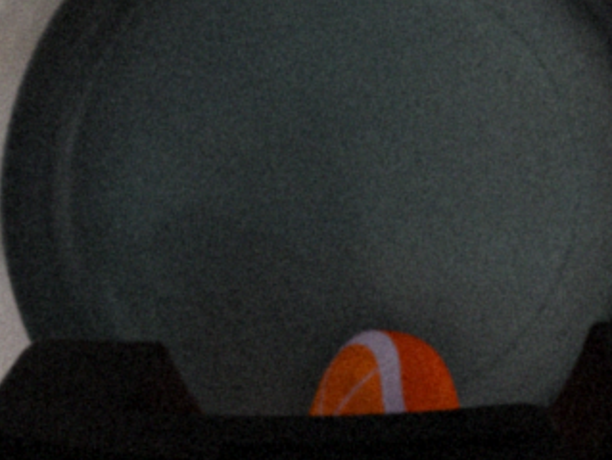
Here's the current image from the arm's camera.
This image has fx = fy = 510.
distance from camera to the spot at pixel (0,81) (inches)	8.3
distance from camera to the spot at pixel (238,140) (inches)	7.3
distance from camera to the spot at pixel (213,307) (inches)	7.2
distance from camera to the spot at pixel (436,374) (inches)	5.3
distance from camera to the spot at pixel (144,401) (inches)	1.9
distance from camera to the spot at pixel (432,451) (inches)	1.5
